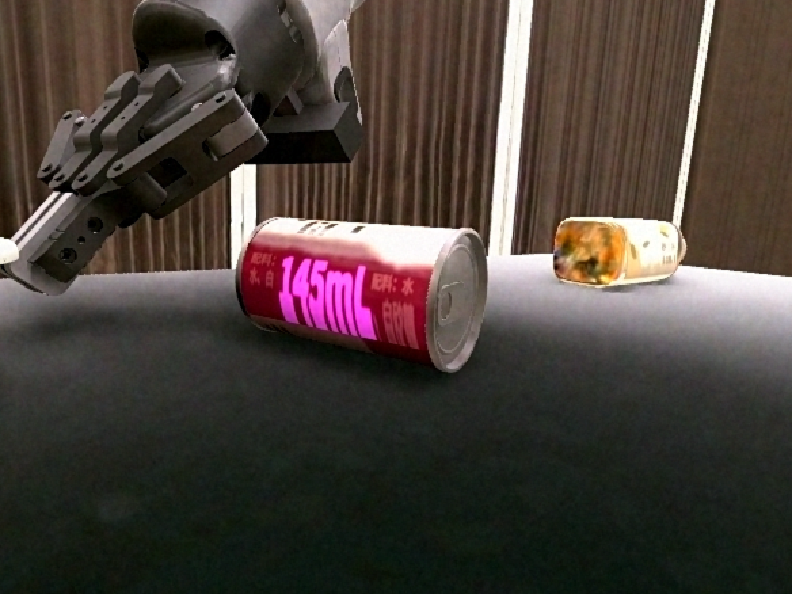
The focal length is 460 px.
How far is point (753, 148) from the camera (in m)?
1.066
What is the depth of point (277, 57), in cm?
23.0
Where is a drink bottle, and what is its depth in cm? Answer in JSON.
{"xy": [621, 258], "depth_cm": 38.5}
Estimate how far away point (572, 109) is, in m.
0.986
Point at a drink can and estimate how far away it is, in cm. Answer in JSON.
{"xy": [313, 281], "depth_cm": 16.5}
